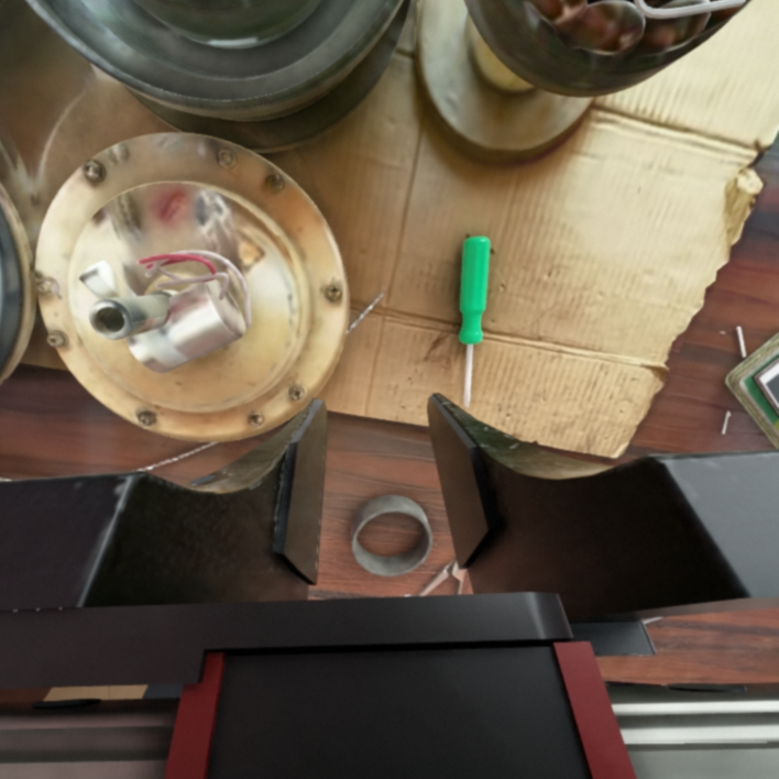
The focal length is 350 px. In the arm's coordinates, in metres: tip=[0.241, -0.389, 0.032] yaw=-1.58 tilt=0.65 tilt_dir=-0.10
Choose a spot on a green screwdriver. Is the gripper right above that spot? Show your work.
Green screwdriver: at (471, 299)
Where the gripper would land: (356, 342)
Error right in the image ≈ 0.083 m
Error up in the image ≈ 0.028 m
Image right, in the arm's axes = (cos(yaw), sin(yaw)) = (cos(-1.58), sin(-1.58)) = (-0.009, -1.000)
Image up, in the arm's axes = (-sin(yaw), cos(yaw)) = (1.000, -0.009)
Move = error right * image right + error up * image up = 0.083 * (-0.009, -1.000) + 0.028 * (1.000, -0.009) = (0.027, -0.083) m
Goal = tip + move = (0.241, -0.389) + (0.027, -0.083) = (0.268, -0.472) m
Length of the move = sqrt(0.027^2 + (-0.083)^2) = 0.087 m
Lined up (within 0.02 m)? 0.087 >= 0.02, so no
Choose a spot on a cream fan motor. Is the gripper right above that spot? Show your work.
Cream fan motor: at (242, 281)
Where the gripper would land: (356, 342)
Error right in the image ≈ -0.053 m
Error up in the image ≈ 0.049 m
Image right, in the arm's axes = (cos(yaw), sin(yaw)) = (cos(-1.58), sin(-1.58)) = (-0.009, -1.000)
Image up, in the arm's axes = (-sin(yaw), cos(yaw)) = (1.000, -0.009)
Move = error right * image right + error up * image up = -0.053 * (-0.009, -1.000) + 0.049 * (1.000, -0.009) = (0.049, 0.053) m
Goal = tip + move = (0.241, -0.389) + (0.049, 0.053) = (0.290, -0.336) m
Length of the move = sqrt(0.049^2 + 0.053^2) = 0.072 m
Lined up (within 0.02 m)? 0.072 >= 0.02, so no
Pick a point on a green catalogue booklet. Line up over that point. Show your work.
Green catalogue booklet: at (753, 401)
Where the gripper would land: (356, 342)
Error right in the image ≈ 0.331 m
Error up in the image ≈ -0.072 m
Image right, in the arm's axes = (cos(yaw), sin(yaw)) = (cos(-1.58), sin(-1.58)) = (-0.009, -1.000)
Image up, in the arm's axes = (-sin(yaw), cos(yaw)) = (1.000, -0.009)
Move = error right * image right + error up * image up = 0.331 * (-0.009, -1.000) + (-0.072) * (1.000, -0.009) = (-0.075, -0.330) m
Goal = tip + move = (0.241, -0.389) + (-0.075, -0.330) = (0.166, -0.719) m
Length of the move = sqrt((-0.075)^2 + (-0.330)^2) = 0.338 m
Lined up already (within 0.02 m)? 0.338 >= 0.02, so no
